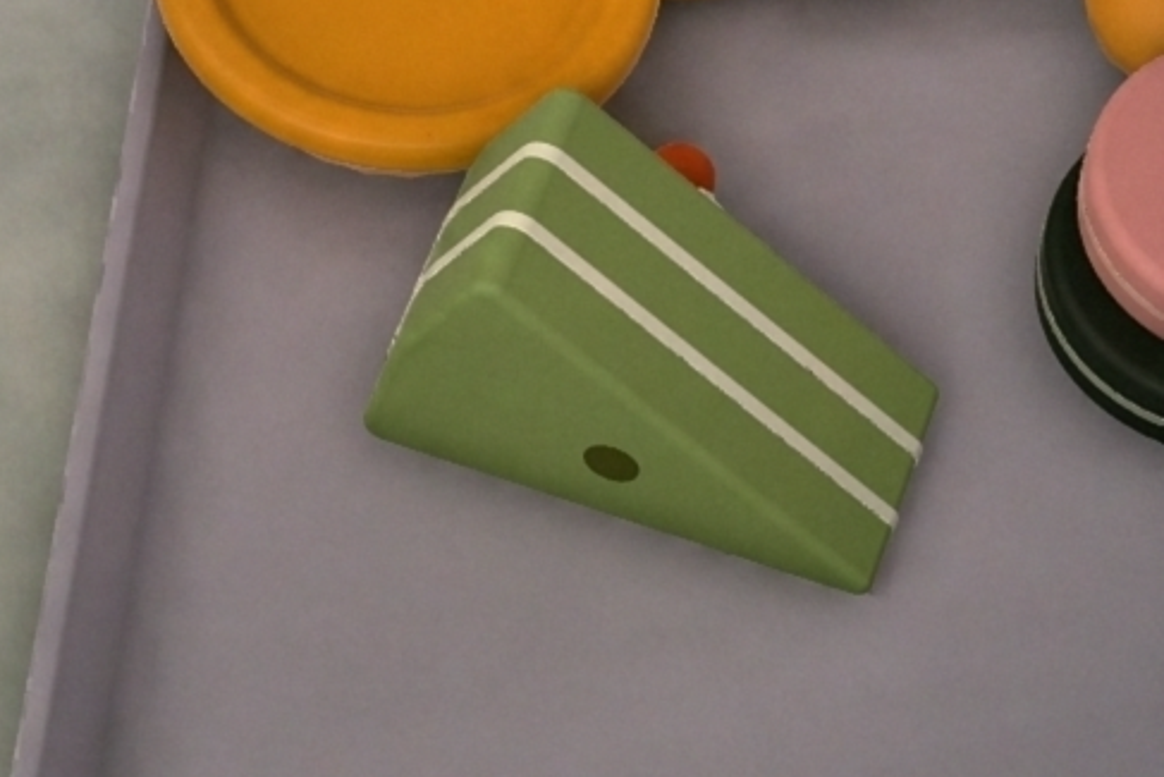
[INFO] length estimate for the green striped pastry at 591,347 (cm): 6.7
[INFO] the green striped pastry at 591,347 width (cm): 3.9
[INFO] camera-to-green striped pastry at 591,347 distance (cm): 59.5
